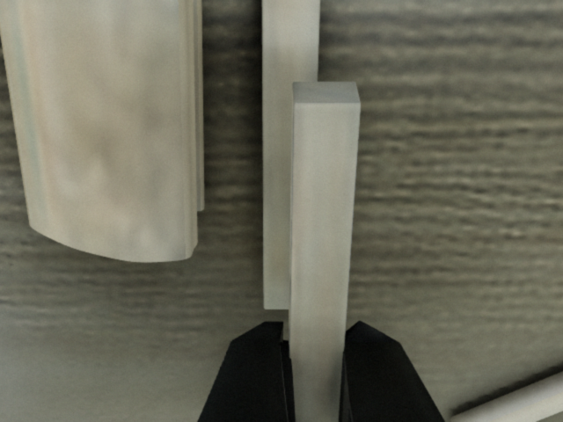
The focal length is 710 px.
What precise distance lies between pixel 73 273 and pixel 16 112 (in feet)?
0.183

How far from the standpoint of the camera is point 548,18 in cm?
13.9

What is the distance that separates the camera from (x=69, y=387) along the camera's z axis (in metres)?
0.184

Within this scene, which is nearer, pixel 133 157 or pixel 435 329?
pixel 133 157

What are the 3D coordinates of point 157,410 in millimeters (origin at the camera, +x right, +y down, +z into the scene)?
(-33, 53, 188)

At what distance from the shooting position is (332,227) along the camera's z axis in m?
0.120

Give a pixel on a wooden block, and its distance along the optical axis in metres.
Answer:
(130, 192), 0.124 metres

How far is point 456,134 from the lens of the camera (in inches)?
5.92

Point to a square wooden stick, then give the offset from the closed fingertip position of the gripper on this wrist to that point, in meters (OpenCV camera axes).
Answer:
(325, 147), offset (0.000, -0.041, -0.033)

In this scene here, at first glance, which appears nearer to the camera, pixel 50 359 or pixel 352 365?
pixel 352 365

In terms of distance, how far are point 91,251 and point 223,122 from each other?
0.128 ft

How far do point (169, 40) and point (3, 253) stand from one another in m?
0.077

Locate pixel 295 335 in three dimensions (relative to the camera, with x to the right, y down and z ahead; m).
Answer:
(0.003, 0.023, 0.132)

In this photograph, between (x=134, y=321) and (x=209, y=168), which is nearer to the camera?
(x=209, y=168)

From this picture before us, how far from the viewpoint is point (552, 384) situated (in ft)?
0.586

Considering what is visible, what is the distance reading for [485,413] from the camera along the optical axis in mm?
183

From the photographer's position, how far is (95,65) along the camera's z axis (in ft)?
0.370

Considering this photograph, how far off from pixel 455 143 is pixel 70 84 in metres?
0.080

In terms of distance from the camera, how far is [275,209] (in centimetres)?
14.7
